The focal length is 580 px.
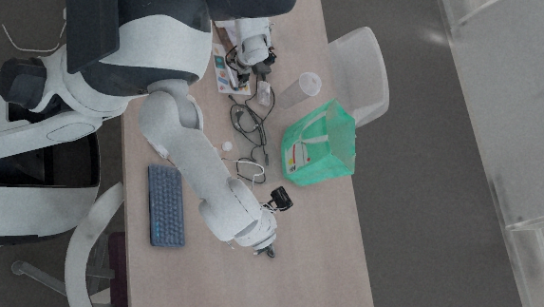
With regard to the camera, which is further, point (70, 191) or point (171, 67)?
point (70, 191)

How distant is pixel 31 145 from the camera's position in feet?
5.903

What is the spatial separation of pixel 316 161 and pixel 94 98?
824mm

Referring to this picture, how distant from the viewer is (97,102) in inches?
62.50

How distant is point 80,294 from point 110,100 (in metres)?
0.565

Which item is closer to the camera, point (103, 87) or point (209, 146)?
point (209, 146)

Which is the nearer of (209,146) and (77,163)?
(209,146)

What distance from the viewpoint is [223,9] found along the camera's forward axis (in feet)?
4.160

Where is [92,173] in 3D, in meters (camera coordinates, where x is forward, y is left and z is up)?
(2.284, 0.704, -0.078)

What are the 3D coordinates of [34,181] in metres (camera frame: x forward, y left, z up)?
(2.157, 0.879, -0.102)

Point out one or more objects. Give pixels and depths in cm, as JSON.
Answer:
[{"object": "blue keyboard", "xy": [159, 181], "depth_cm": 186.2}, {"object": "armchair", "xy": [76, 281], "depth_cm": 167.2}, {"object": "green tote bag", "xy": [318, 135], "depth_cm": 206.6}, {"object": "clear container", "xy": [290, 95], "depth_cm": 221.7}]

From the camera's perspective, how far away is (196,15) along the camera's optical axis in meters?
1.308

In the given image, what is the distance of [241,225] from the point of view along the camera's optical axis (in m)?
1.218

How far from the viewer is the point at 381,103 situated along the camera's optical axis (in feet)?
8.164

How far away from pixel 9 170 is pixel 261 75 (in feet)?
3.213

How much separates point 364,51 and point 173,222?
1249 millimetres

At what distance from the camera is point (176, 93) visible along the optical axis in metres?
1.364

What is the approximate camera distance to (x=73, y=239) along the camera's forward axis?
171.1 centimetres
